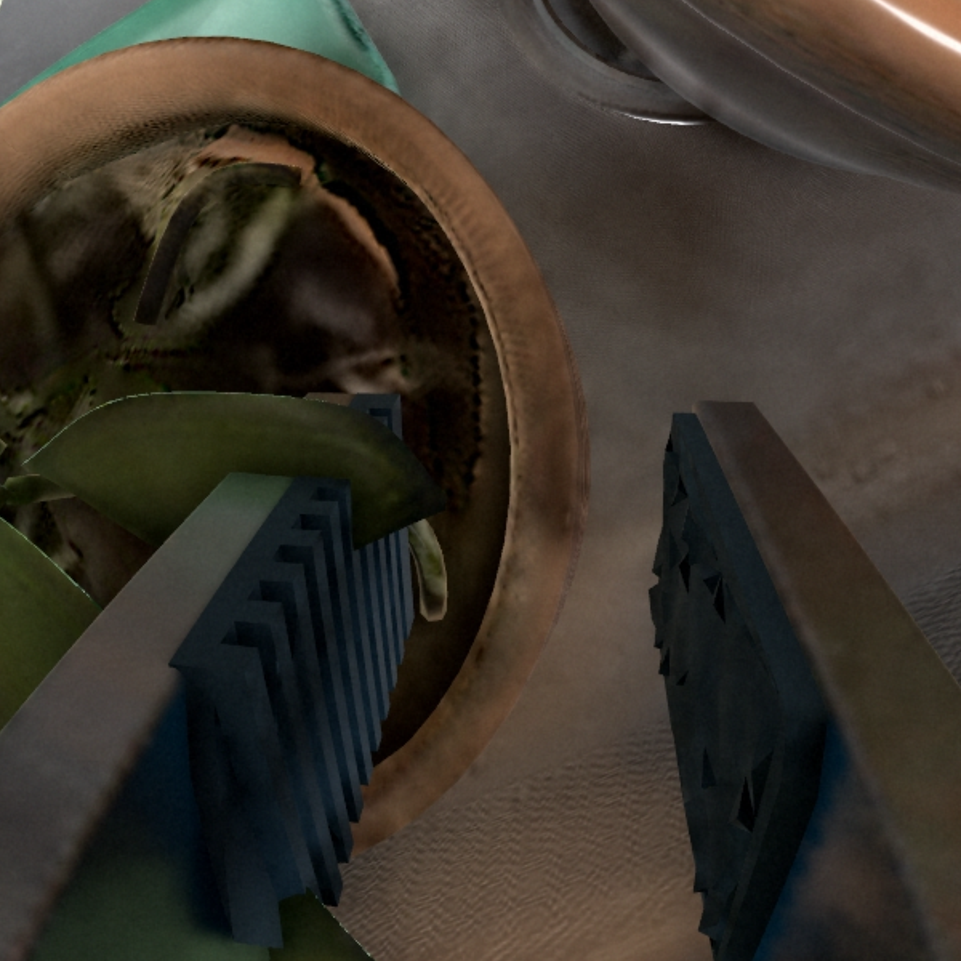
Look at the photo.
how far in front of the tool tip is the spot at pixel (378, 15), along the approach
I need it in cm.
About 13.5 cm.
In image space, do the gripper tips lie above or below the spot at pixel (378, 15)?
Below.
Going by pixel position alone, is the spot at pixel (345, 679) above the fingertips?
No.
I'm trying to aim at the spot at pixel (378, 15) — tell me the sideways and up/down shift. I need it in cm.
Left 4.2 cm, up 6.8 cm.
